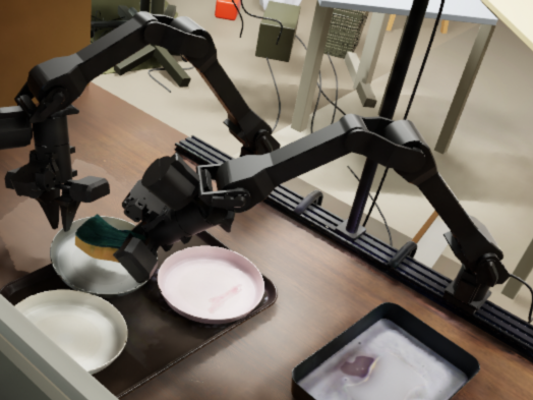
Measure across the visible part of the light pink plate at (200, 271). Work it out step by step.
Actual span ≈ 18.5 cm
Opposite edges: (157, 284), (264, 284)
Span in the image = 264 - 157 = 107 px
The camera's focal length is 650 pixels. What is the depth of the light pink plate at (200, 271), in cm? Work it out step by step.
Depth = focal length * actual span / span in the image = 650 * 18.5 / 107 = 112.4 cm
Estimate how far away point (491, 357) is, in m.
1.089
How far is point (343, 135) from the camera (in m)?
0.908
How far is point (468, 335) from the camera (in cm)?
112.4
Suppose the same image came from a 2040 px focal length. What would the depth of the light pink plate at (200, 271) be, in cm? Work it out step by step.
Depth = focal length * actual span / span in the image = 2040 * 18.5 / 107 = 352.7 cm
